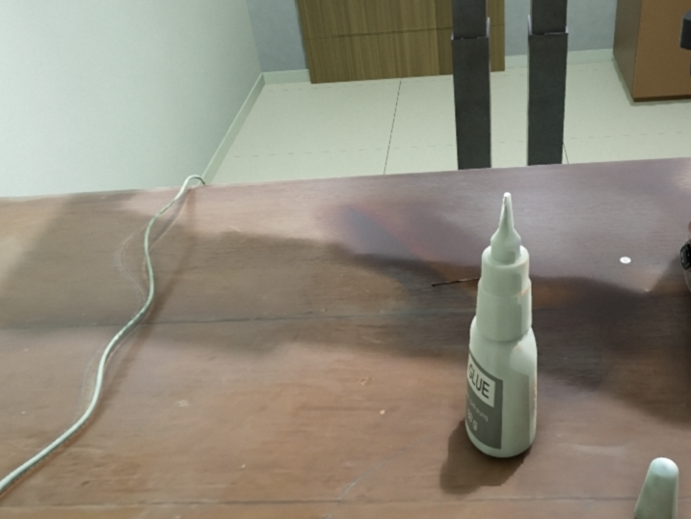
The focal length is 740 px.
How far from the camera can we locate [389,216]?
20.89 inches

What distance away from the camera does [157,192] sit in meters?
0.608

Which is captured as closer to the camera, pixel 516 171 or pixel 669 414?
pixel 669 414

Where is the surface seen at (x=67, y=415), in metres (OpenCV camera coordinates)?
(-0.149, 0.085, 0.406)

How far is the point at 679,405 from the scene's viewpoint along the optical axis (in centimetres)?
34.9

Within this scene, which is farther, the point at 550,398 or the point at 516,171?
the point at 516,171

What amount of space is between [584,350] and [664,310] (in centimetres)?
5.8

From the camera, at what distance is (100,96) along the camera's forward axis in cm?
188.6

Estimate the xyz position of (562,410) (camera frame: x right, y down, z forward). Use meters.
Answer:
(0.108, 0.075, 0.358)

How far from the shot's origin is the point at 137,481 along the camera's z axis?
0.360 m

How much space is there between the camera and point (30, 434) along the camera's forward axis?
0.398m

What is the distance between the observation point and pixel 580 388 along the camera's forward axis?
14.49 inches

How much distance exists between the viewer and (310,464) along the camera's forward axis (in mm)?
353

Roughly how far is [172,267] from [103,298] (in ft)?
0.161

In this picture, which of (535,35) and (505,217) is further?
(535,35)

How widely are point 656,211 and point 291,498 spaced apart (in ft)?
1.031

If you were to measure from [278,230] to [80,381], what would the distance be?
0.174 metres

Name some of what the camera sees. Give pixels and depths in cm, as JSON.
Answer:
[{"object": "glue bottle", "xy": [496, 368], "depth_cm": 31.5}]
